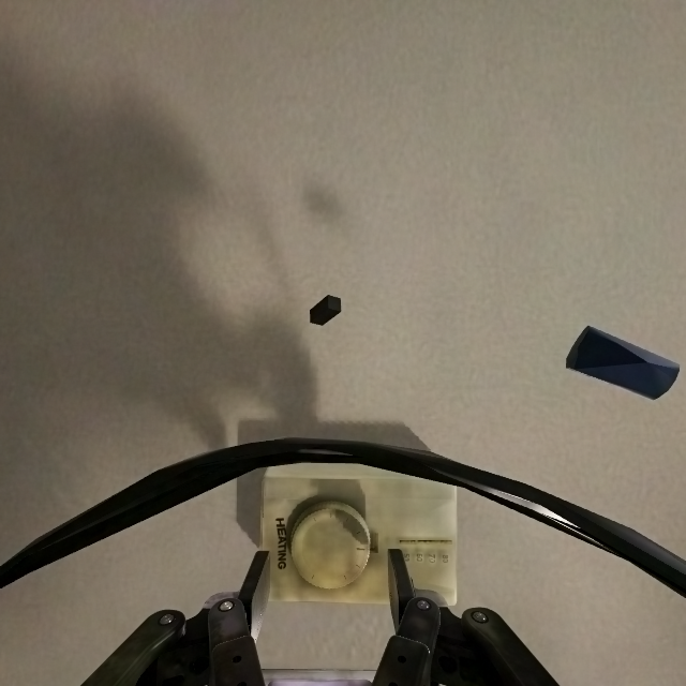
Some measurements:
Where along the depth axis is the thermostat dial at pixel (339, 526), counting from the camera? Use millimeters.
189 millimeters.
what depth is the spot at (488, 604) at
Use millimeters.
233 millimeters.
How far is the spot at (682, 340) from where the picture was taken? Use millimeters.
241 millimeters.
